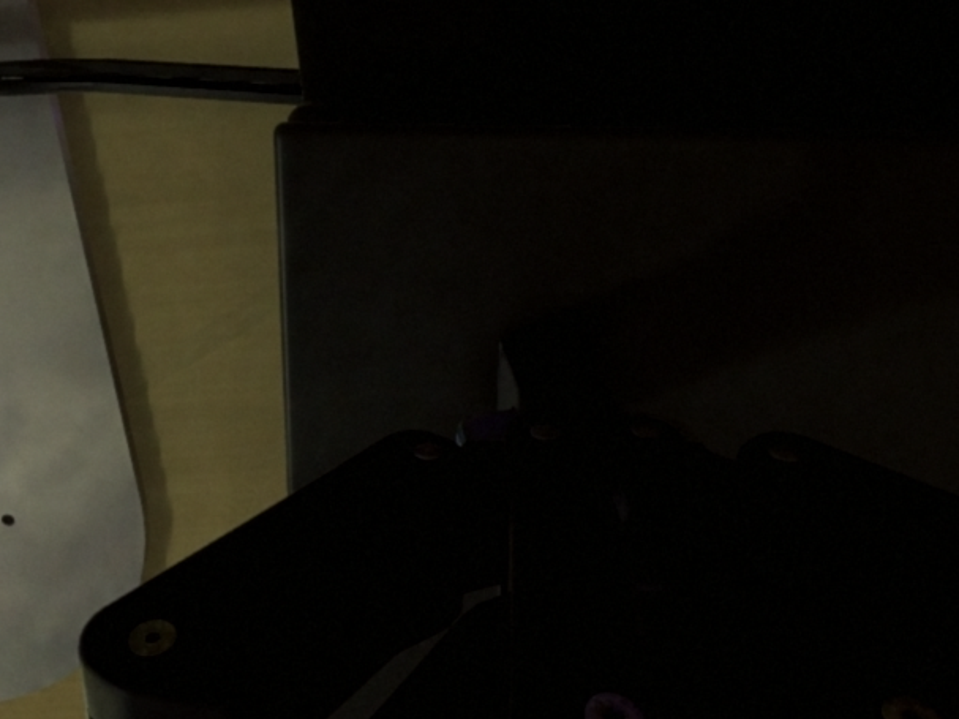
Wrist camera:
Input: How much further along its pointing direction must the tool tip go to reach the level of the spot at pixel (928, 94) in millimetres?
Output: 27
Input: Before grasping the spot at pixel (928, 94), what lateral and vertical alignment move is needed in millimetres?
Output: 84 to the right, 56 up
